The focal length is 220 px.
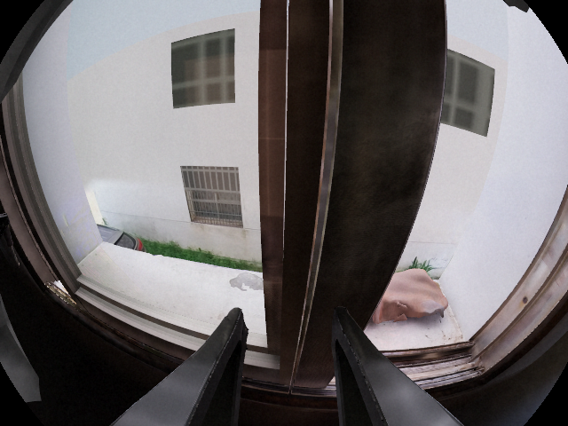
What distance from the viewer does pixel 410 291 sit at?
1.163 ft

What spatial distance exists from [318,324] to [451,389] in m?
0.302

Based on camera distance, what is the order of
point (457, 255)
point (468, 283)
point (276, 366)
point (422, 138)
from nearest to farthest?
point (422, 138) → point (276, 366) → point (468, 283) → point (457, 255)

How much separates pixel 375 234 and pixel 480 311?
0.382 metres

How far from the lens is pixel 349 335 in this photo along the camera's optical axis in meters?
0.067

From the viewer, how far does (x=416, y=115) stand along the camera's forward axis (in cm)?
6.5

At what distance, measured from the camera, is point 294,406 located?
20.6 cm

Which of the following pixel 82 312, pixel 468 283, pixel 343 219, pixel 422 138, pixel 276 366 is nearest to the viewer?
pixel 422 138

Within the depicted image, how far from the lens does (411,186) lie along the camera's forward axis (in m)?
0.078

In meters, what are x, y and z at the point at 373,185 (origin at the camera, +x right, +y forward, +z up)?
(0.035, 0.081, 0.011)

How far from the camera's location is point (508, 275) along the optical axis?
20.4 centimetres

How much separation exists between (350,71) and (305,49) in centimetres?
1.7

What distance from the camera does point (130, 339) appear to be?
0.241 meters

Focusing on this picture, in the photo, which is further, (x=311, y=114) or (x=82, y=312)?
(x=82, y=312)

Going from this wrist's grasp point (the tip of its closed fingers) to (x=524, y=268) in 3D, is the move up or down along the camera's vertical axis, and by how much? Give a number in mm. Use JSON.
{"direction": "down", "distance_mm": 33}

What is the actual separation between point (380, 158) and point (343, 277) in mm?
62

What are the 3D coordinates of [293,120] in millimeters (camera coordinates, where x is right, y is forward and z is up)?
(3, 74, 33)

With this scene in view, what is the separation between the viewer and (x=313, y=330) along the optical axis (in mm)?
137

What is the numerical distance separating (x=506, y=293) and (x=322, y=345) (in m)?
0.321

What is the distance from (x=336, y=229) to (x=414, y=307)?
35.6cm

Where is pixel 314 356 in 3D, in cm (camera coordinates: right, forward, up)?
(2.6, 15.9, -12.2)

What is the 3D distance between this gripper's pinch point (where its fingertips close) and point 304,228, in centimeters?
4.1

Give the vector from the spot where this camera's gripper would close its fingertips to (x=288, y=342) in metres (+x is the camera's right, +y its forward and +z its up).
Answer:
(0.002, 0.058, -0.052)

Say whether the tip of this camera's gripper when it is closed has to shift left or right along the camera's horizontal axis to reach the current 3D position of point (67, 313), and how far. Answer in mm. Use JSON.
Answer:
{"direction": "left", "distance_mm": 444}

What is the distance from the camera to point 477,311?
25.9 cm

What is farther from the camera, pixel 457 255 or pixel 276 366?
pixel 457 255

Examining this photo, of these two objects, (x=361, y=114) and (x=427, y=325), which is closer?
(x=361, y=114)
